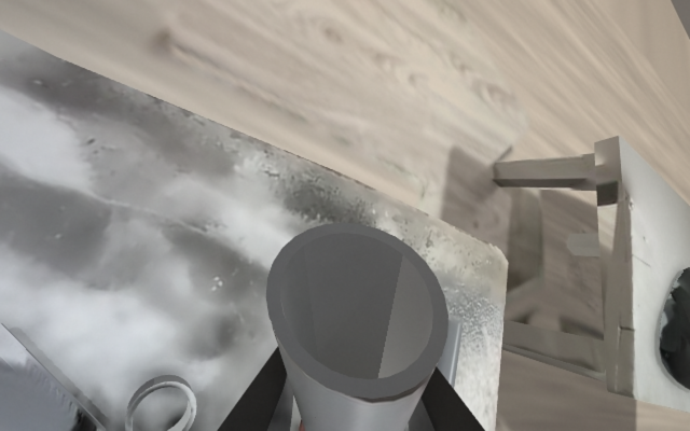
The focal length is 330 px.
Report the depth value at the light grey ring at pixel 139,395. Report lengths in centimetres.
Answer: 14.4 centimetres.
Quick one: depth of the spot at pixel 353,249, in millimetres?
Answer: 68 millimetres.
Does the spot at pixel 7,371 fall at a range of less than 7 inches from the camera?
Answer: Yes.
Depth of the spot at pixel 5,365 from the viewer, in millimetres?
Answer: 114 millimetres.
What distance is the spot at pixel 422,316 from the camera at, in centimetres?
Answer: 6.3 centimetres.
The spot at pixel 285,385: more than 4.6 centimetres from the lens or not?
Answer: Yes.
